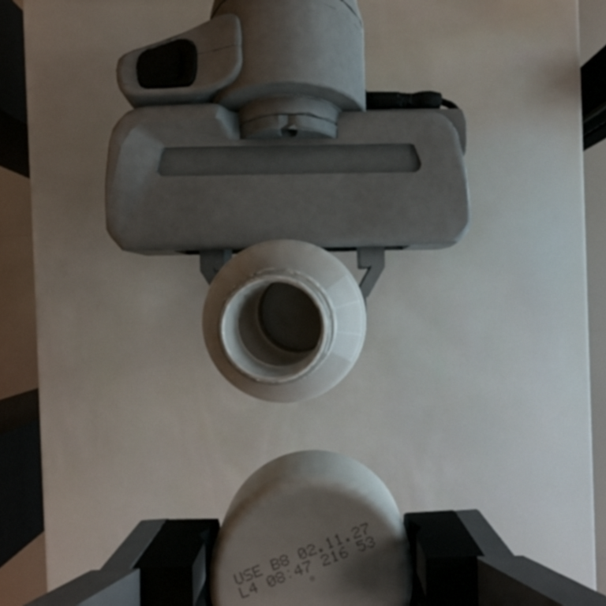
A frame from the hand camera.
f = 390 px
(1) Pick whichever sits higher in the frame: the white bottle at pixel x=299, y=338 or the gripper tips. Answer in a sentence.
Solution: In the frame, the white bottle at pixel x=299, y=338 appears higher than the gripper tips.
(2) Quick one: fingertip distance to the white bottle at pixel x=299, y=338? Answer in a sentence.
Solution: The gap is 21.8 cm.
